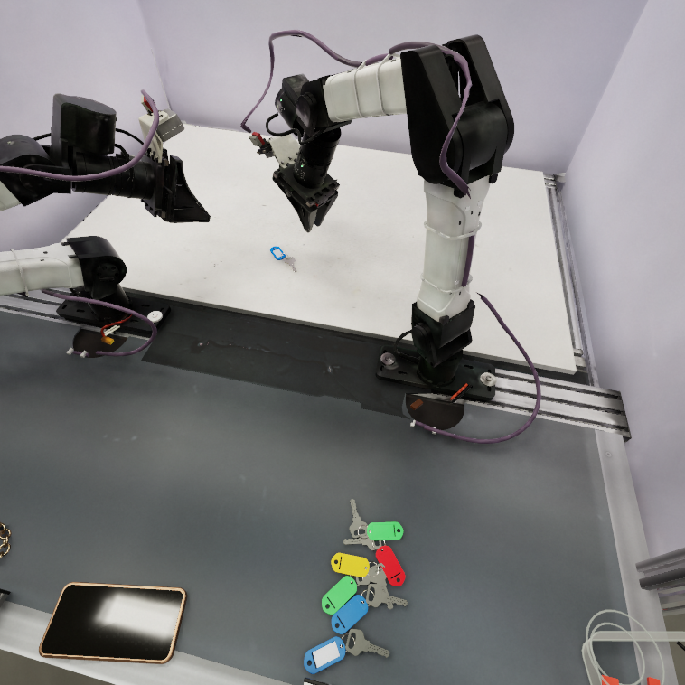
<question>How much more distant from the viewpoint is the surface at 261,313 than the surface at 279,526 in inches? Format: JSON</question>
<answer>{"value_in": 9.5}</answer>
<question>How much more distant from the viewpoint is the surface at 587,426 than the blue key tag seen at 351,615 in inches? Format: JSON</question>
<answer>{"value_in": 6.7}</answer>
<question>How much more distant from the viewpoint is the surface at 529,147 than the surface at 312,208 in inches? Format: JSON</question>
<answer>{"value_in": 15.4}</answer>
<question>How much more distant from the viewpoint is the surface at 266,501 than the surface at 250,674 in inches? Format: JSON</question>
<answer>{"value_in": 4.6}</answer>
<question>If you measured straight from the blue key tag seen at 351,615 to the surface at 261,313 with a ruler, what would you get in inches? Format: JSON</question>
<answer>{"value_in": 20.5}</answer>
